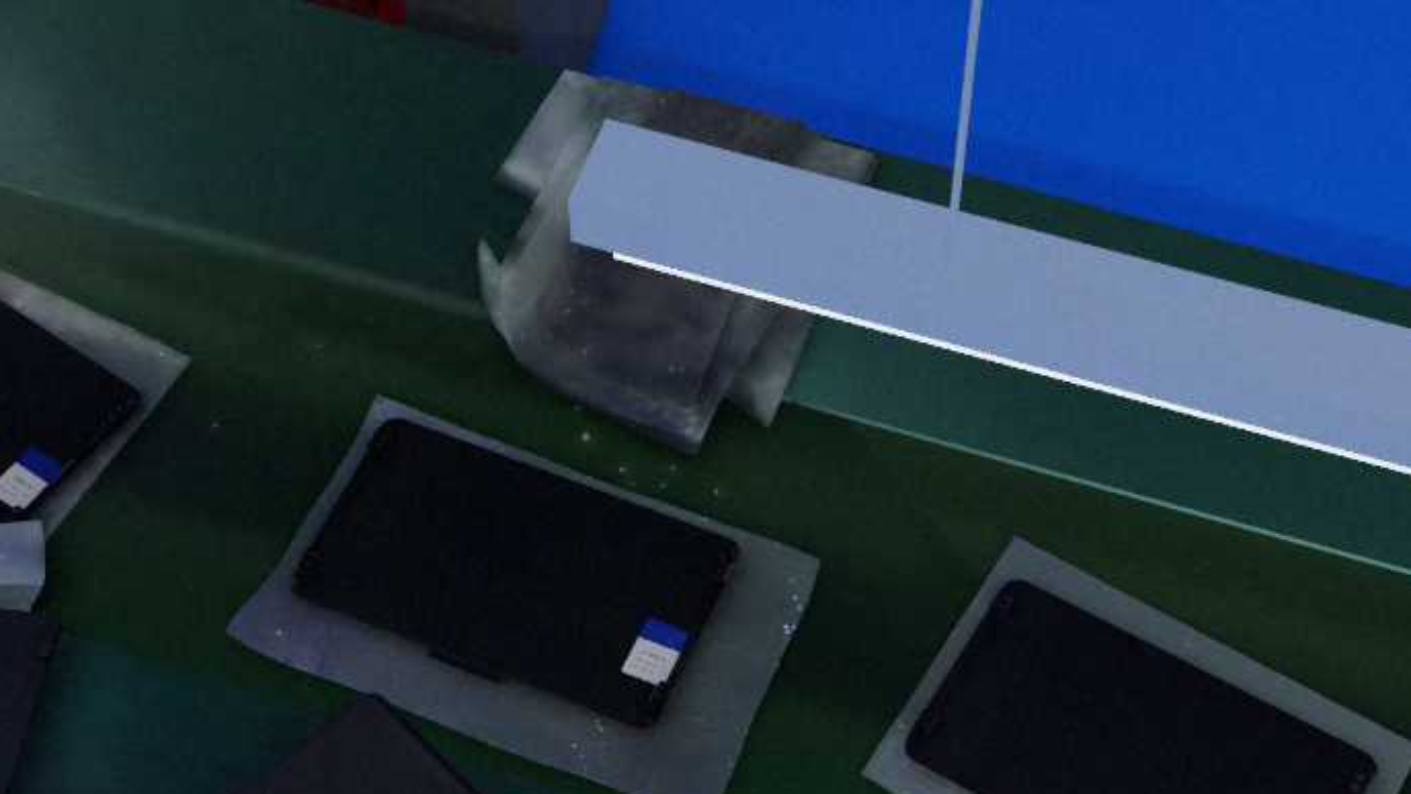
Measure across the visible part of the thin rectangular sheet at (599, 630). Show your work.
True size: about 42.7 cm
Edge pixels: (305, 520), (764, 692)
Size in pixels = sqrt((764 - 305)^2 + (692 - 520)^2) = 490 px
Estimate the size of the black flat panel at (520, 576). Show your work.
True size: about 34.0 cm
Edge pixels: (332, 507), (697, 641)
Size in pixels = sqrt((697 - 332)^2 + (641 - 507)^2) = 389 px
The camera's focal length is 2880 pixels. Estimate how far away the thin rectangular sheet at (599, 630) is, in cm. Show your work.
Depth = focal length * true size / size in pixels = 2880 * 42.7 / 490 = 251.0 cm
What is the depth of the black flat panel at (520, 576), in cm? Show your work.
Depth = focal length * true size / size in pixels = 2880 * 34.0 / 389 = 251.7 cm
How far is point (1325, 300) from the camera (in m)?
2.604
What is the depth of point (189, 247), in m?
2.654
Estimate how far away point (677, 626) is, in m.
2.416
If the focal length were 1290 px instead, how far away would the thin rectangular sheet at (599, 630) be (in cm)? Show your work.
Depth = focal length * true size / size in pixels = 1290 * 42.7 / 490 = 112.4 cm
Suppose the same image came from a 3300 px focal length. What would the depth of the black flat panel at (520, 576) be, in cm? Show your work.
Depth = focal length * true size / size in pixels = 3300 * 34.0 / 389 = 288.4 cm
